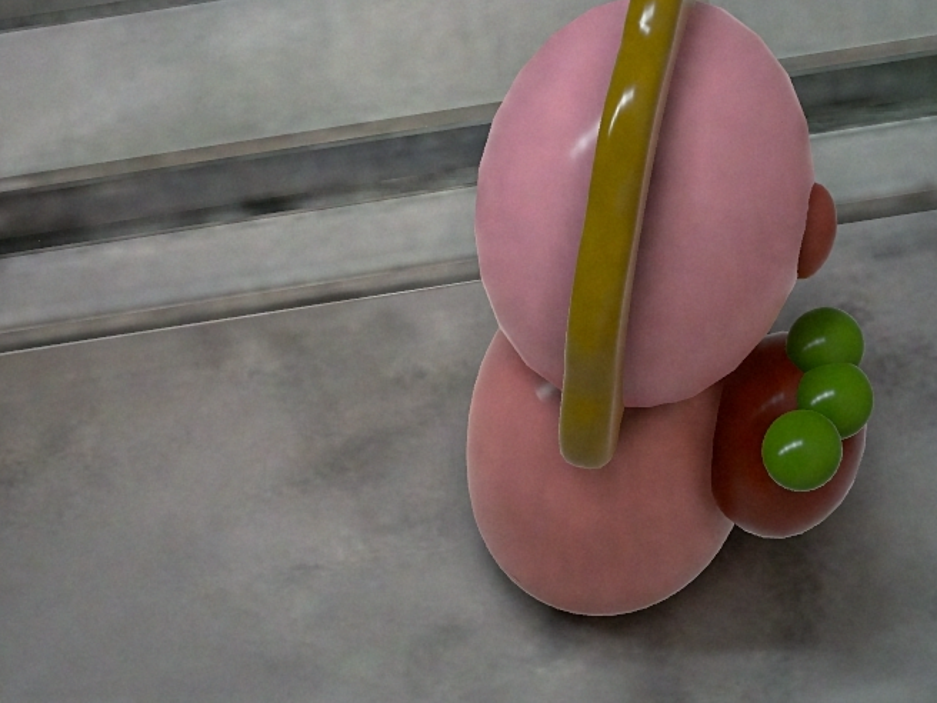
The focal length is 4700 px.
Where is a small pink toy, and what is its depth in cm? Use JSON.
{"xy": [696, 225], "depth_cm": 45.7}
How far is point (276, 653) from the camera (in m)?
0.49
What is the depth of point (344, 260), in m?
0.52
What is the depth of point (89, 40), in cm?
53.3
